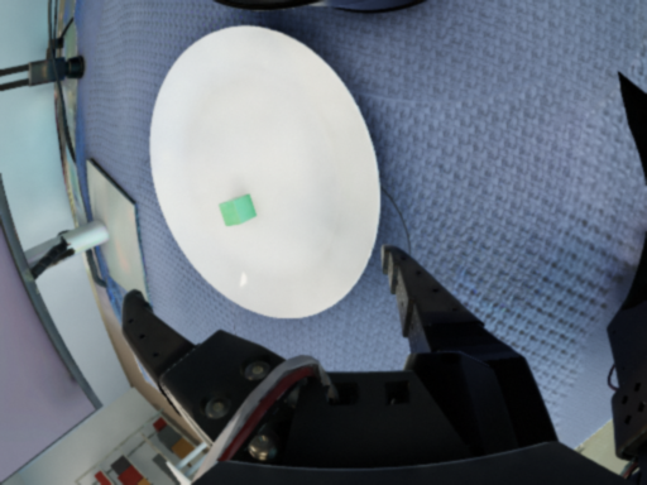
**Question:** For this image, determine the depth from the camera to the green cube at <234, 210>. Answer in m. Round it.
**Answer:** 0.25

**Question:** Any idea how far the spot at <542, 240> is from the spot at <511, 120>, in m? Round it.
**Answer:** 0.07

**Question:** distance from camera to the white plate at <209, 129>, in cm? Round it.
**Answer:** 26

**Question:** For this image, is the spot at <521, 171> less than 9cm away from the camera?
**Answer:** no

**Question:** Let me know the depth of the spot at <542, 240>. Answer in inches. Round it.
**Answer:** 6

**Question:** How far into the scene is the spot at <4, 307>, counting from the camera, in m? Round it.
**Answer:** 0.28

